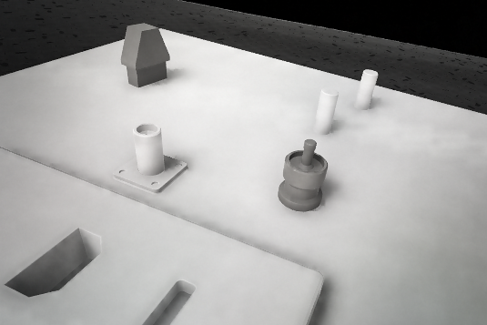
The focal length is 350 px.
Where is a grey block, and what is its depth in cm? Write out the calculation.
Location: (142, 51)
Opposite edges: (121, 60), (165, 45)
Span in the image = sqrt((165 - 121)^2 + (60 - 45)^2) = 46 px
Real span: about 2.2 cm
Depth = focal length * real span / span in the image = 350 * 2.2 / 46 = 16.7 cm
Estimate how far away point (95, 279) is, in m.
0.076
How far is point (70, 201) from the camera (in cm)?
9.3
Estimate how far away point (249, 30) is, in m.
0.292
